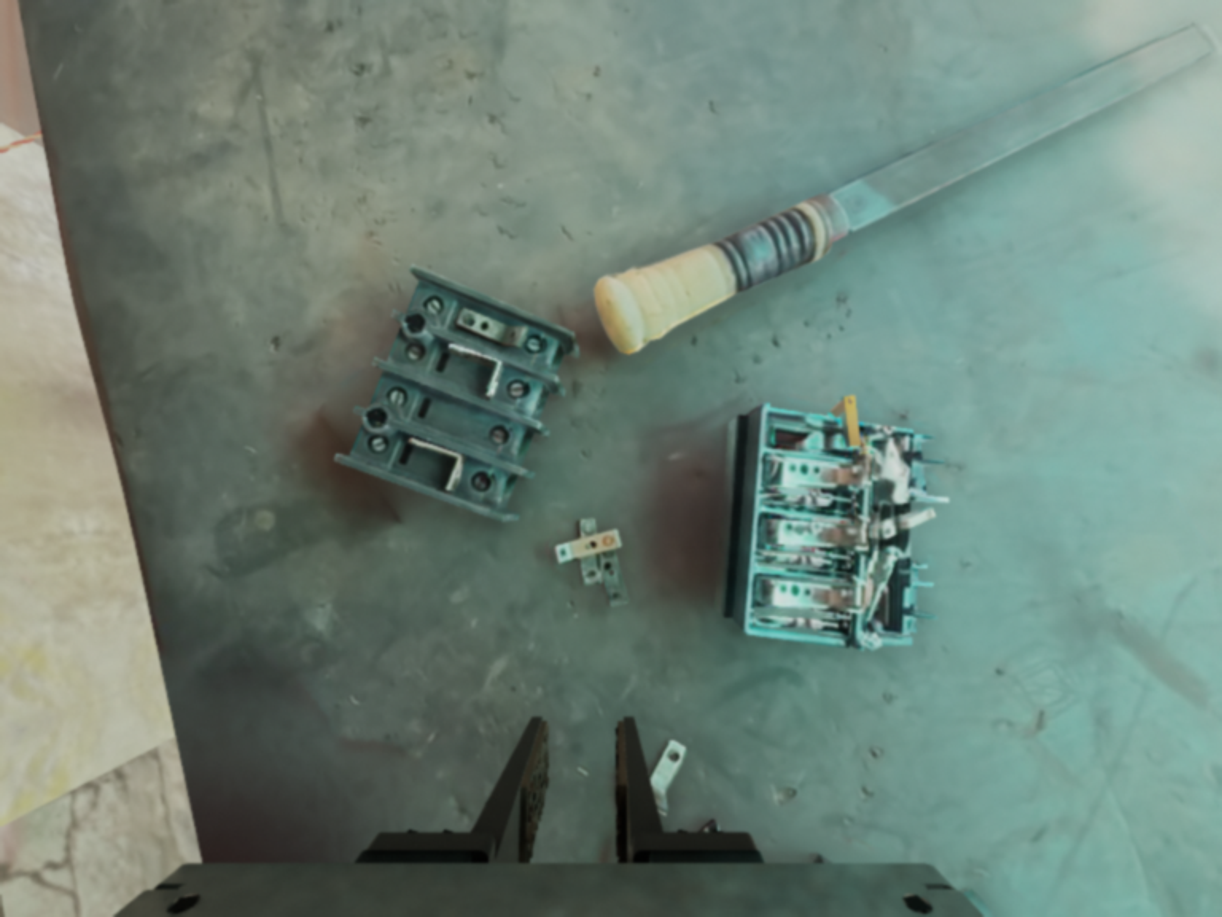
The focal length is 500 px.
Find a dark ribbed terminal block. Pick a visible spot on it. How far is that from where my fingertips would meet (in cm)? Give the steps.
Where the fingertips would meet: pixel (582, 754), depth ≈ 18.5 cm
Dark ribbed terminal block: pixel (497, 430), depth ≈ 21.1 cm
Forward = object depth - fingertip depth = 21.1 - 18.5 = 2.6 cm
Right of the fingertips ≈ -3.7 cm
Down from the fingertips ≈ -12.1 cm
Total distance = √(forward² + right² + down²) = √(2.6² + (-3.7)² + (-12.1)²) = 12.9 cm
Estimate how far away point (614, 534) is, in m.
0.23
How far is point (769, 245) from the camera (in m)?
0.21
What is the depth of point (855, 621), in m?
0.18
